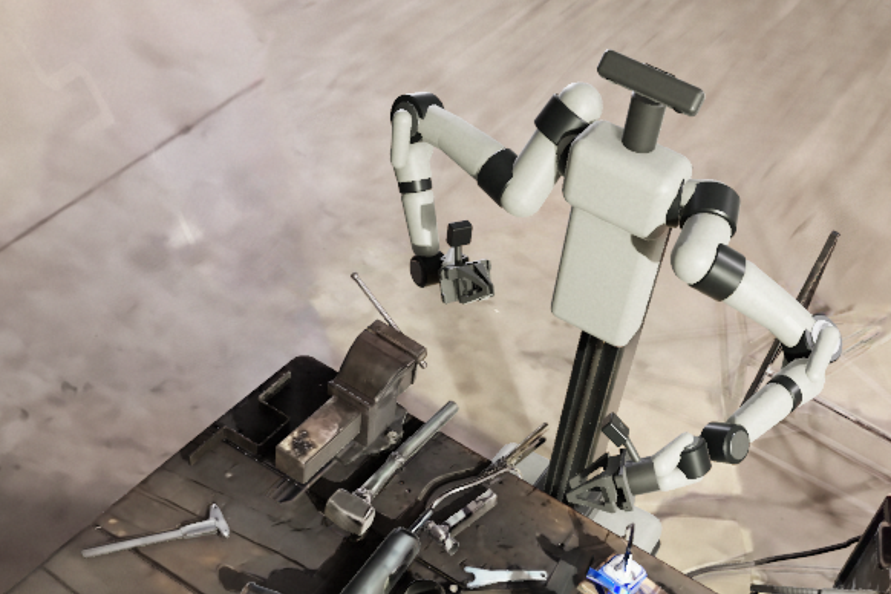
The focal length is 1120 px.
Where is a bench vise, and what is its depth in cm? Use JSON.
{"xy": [369, 368], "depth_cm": 192.7}
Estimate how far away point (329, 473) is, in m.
1.945
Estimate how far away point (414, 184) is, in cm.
210.8
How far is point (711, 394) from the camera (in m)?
3.469
